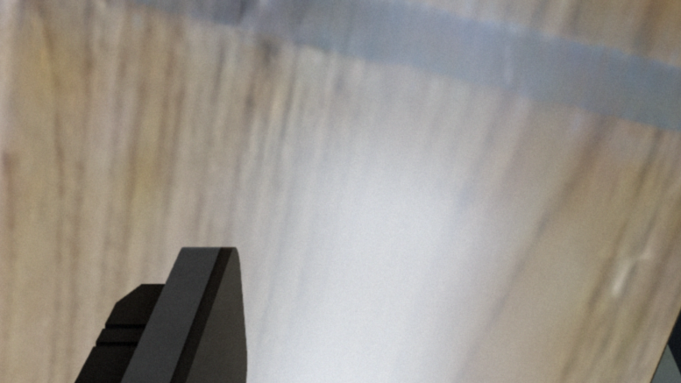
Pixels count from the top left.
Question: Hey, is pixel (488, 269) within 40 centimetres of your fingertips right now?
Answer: yes

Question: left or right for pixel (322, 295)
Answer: left

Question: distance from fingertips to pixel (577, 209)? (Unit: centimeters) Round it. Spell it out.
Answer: eighteen centimetres

